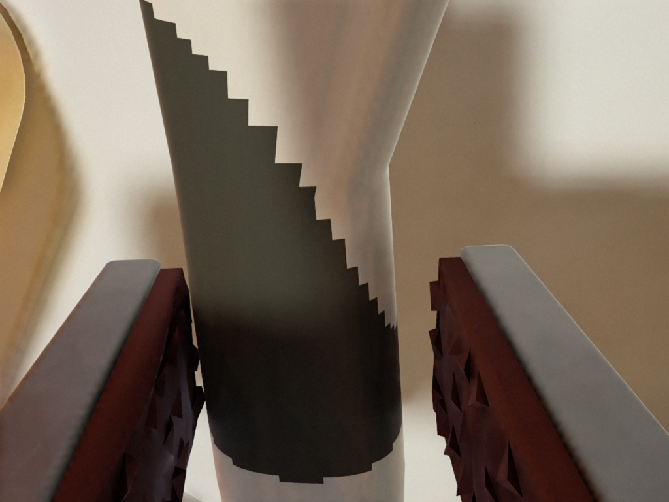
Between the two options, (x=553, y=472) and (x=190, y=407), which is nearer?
(x=553, y=472)

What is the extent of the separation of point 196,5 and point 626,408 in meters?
0.04

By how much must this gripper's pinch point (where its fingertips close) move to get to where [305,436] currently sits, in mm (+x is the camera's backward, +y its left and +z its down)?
(3, 1, 9)

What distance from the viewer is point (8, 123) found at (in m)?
0.19

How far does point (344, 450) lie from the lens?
0.07 m

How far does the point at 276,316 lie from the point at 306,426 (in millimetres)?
14

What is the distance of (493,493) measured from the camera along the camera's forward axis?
0.167 feet

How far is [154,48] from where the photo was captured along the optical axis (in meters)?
0.05

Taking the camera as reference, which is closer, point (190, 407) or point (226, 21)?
point (226, 21)

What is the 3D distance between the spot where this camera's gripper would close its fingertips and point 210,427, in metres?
0.01

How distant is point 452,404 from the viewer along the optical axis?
0.211ft

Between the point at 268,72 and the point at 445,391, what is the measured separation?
1.31 inches

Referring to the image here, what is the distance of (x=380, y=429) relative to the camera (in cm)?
7.3

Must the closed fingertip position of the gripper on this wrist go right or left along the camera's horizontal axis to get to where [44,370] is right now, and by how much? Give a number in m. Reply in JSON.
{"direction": "left", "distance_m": 0.018}

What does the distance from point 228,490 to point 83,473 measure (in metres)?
0.04

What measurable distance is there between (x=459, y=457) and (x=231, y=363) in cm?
2.2

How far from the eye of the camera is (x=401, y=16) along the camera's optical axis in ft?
0.16

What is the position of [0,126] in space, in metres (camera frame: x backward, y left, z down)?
(-0.183, 0.083, -0.031)

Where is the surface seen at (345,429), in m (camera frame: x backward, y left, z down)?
(-0.071, -0.001, 0.017)

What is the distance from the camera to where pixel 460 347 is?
61mm

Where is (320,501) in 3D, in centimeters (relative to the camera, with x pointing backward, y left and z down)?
(-7.7, 0.1, 2.6)

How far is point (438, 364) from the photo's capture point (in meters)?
0.07
